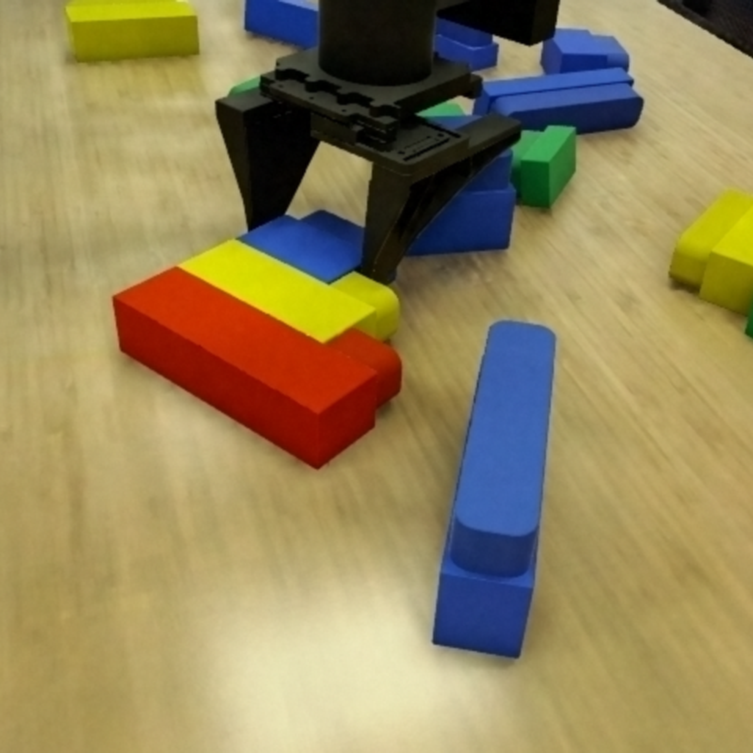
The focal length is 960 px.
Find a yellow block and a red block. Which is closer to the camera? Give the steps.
Yellow block: at (245, 273), depth ≈ 46.6 cm
Red block: at (314, 407), depth ≈ 39.0 cm
Compare the depths: 39.0 < 46.6
Answer: red block
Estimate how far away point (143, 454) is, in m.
0.406
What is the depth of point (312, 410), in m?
0.388
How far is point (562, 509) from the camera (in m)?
0.400
